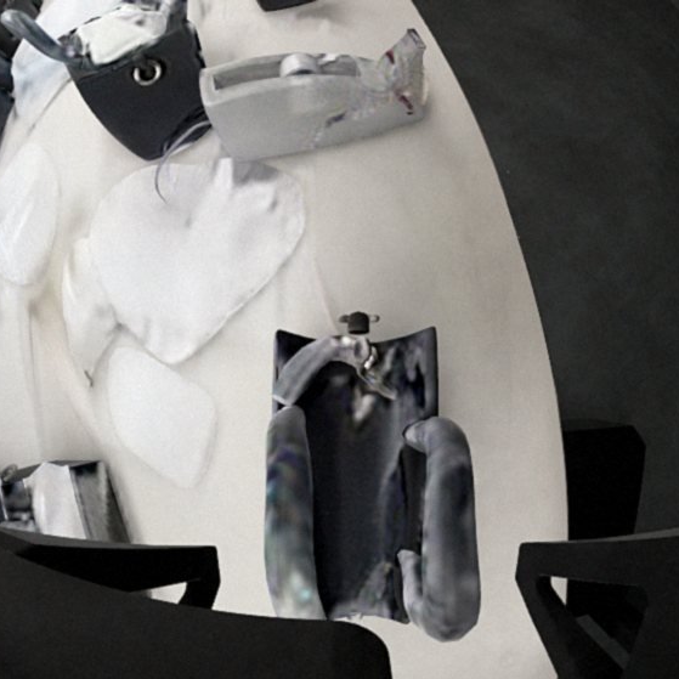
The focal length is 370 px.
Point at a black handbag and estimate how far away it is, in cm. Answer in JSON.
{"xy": [374, 497], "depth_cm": 20.3}
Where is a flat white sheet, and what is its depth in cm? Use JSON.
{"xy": [198, 237], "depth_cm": 30.9}
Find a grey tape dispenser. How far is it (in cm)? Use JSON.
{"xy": [287, 86], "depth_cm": 23.6}
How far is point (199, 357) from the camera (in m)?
0.326
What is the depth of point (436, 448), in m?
0.119
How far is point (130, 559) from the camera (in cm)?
6.1
